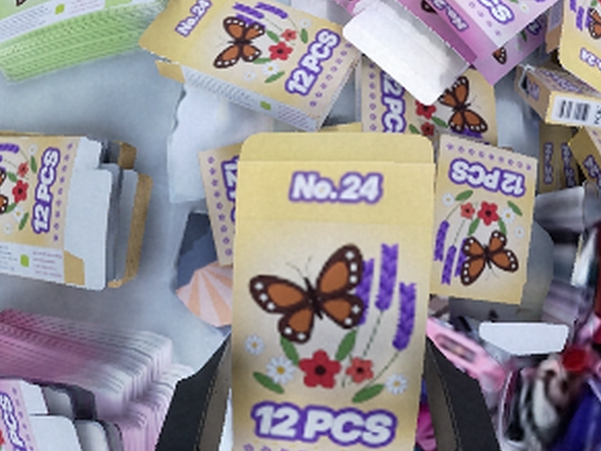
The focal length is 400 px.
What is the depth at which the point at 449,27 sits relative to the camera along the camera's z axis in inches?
7.62

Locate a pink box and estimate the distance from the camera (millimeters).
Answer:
(424, 52), 212 millimeters

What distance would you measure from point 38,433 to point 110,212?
0.12 m

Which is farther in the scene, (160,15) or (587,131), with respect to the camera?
(160,15)

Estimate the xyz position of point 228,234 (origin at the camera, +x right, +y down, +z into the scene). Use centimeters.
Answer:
(-4.0, 0.5, 22.2)

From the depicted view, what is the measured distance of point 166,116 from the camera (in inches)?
9.61

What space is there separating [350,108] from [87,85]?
0.18 metres

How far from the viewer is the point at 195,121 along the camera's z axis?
0.796 ft

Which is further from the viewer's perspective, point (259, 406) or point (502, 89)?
point (502, 89)

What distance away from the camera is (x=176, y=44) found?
0.22 metres

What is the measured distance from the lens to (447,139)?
210 mm

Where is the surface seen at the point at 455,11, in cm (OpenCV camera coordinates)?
(7.7, -11.4, 18.1)

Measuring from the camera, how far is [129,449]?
7.37 inches

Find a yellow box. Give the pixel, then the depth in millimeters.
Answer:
(331, 346), 127 millimeters

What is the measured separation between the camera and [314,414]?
0.13 metres

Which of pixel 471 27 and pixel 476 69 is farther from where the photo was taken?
pixel 476 69

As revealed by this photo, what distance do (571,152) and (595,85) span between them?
1.88 inches

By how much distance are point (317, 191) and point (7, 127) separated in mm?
254

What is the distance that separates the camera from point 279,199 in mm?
133
